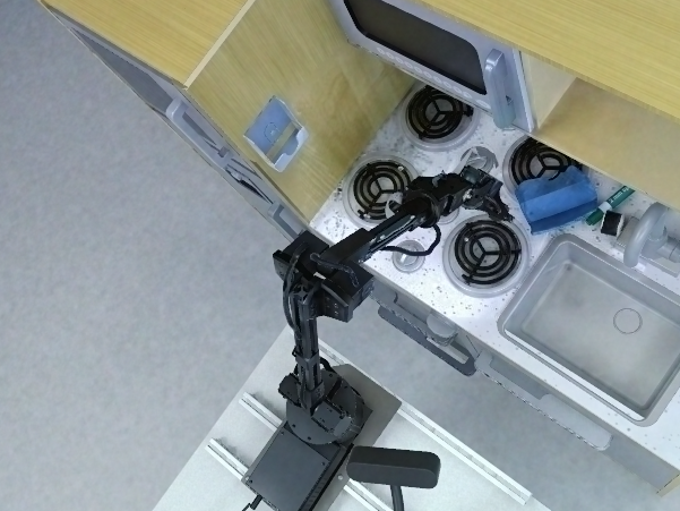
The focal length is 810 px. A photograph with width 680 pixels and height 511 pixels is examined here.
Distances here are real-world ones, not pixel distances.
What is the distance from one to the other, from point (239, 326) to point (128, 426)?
0.373 m

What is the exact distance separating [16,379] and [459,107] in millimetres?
1466

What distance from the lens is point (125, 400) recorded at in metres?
2.040

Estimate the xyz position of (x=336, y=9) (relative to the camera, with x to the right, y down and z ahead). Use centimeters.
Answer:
(-0.5, -33.1, 108.8)

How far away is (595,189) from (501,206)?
0.196 metres

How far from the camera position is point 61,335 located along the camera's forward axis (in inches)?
84.98

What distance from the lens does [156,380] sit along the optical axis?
6.669 ft

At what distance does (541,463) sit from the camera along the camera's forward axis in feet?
5.589

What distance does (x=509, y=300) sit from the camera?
3.996 ft

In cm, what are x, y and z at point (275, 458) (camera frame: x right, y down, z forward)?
(-9.0, 28.3, 112.6)

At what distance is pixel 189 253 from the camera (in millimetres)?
2124

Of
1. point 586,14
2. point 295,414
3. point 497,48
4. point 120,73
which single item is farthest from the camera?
point 120,73

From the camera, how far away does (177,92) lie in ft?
3.305

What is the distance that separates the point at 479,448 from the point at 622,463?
1.060 feet

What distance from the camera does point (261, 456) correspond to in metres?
1.179

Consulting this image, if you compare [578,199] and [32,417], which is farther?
[32,417]

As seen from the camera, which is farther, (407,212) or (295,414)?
(295,414)
